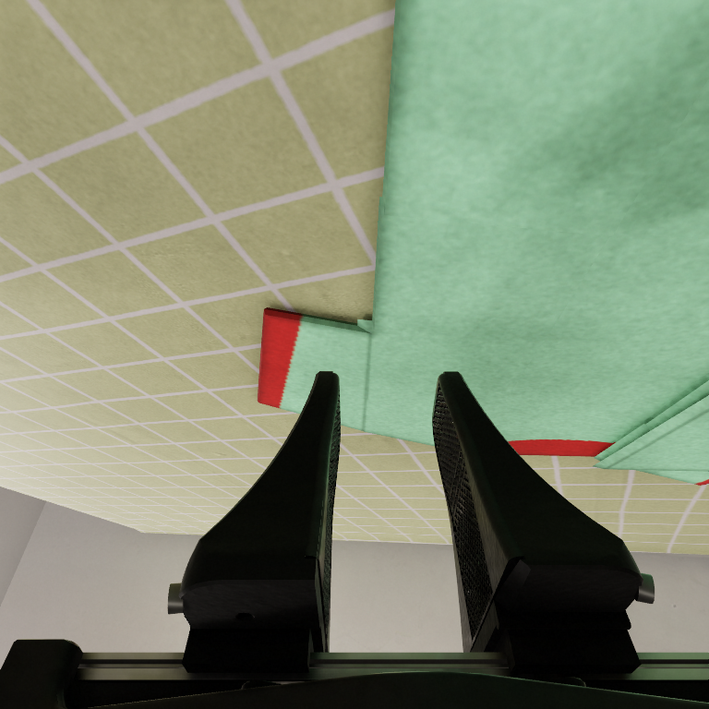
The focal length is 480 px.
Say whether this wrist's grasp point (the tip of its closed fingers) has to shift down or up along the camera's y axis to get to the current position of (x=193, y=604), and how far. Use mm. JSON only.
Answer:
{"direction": "down", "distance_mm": 30}

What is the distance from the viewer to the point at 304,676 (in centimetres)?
8.9

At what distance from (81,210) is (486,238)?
0.144 m

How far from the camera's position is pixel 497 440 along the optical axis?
115 mm

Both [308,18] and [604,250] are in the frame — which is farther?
[604,250]

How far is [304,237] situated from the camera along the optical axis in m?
0.173

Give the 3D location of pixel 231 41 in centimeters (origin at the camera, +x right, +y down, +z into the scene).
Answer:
(-3.0, -7.7, 11.8)

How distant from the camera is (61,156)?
0.154m

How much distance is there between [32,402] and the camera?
34.7cm

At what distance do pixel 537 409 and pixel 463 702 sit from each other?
0.210 meters

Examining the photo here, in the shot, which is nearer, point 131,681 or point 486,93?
point 131,681

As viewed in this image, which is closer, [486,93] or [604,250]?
[486,93]

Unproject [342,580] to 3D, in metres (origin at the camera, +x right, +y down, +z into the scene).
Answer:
(-0.015, 0.298, 0.636)

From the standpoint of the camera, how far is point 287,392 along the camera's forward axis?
0.898ft

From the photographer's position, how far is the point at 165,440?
38.8 centimetres

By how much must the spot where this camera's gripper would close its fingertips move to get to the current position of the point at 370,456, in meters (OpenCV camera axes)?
(0.002, 0.064, 0.214)

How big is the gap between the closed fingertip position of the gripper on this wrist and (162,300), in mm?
124

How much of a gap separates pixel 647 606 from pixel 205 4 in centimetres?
61.3

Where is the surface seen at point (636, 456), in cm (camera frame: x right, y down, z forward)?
(15.9, 5.8, 27.1)

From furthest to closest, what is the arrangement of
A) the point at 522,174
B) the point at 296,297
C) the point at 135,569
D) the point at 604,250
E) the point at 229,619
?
the point at 135,569, the point at 296,297, the point at 604,250, the point at 522,174, the point at 229,619

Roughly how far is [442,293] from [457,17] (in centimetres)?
9.4

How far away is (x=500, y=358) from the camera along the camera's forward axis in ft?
0.714

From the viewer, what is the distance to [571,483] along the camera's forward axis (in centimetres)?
36.5

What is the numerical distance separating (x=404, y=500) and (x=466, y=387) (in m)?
0.352

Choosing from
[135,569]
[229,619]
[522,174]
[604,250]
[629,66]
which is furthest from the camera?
[135,569]

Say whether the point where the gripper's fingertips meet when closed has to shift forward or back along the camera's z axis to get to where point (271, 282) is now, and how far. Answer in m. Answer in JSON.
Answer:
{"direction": "forward", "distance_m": 0.046}

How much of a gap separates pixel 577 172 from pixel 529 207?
1.6 centimetres
